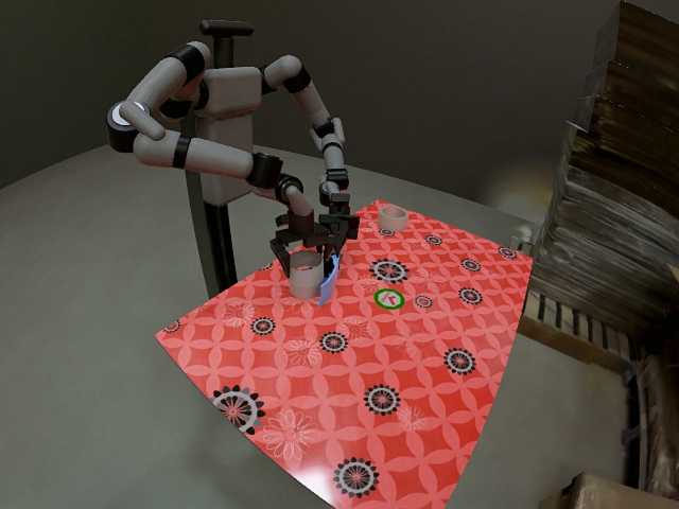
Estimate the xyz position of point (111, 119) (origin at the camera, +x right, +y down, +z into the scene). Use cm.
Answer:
(-39.9, -23.7, 41.9)

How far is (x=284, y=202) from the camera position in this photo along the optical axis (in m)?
0.598

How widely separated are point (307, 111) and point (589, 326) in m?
1.971

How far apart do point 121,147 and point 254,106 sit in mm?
467

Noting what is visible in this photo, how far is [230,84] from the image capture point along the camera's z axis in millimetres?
721

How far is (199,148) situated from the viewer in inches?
19.37

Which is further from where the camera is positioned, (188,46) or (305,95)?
(305,95)

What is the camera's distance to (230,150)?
1.721 ft

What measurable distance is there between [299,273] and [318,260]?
76 millimetres

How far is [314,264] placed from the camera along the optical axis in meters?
0.744

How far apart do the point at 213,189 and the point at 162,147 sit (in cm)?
42.1

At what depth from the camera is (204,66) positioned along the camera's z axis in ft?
1.940

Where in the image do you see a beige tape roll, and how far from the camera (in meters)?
[387, 213], 1.068 meters

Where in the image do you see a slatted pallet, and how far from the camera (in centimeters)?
[586, 337], 142.6 centimeters

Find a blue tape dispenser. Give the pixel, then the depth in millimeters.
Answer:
(326,283), 677 millimeters

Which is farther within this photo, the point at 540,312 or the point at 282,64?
the point at 540,312

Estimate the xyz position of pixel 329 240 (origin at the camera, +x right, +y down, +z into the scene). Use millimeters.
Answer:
(-22, -31, 679)

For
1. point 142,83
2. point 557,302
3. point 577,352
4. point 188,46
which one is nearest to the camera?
point 142,83

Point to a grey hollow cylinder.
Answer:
(295, 278)

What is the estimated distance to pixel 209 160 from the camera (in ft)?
1.655

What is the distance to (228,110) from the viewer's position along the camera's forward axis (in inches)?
29.89
